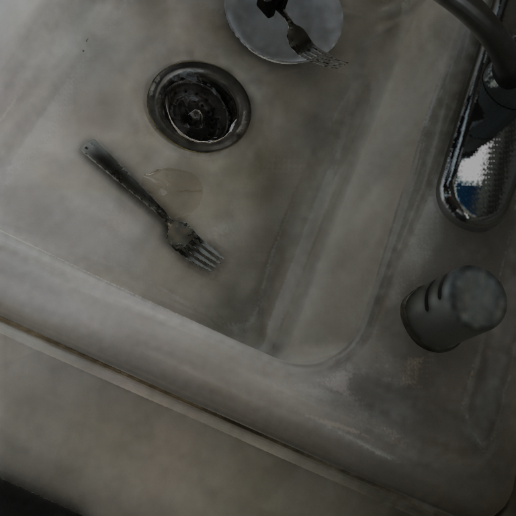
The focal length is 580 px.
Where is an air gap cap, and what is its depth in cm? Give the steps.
Location: (446, 314)
Endpoints: (407, 332), (501, 284)
Size in the image = √((501 - 407)² + (332 - 284)²) = 106 px
Actual size ≈ 6.7 cm
Distance = focal length · actual size / size in the image = 580 · 6.7 / 106 = 36.7 cm
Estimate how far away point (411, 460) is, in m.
0.341
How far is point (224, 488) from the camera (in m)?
0.331
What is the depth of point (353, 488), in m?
0.346
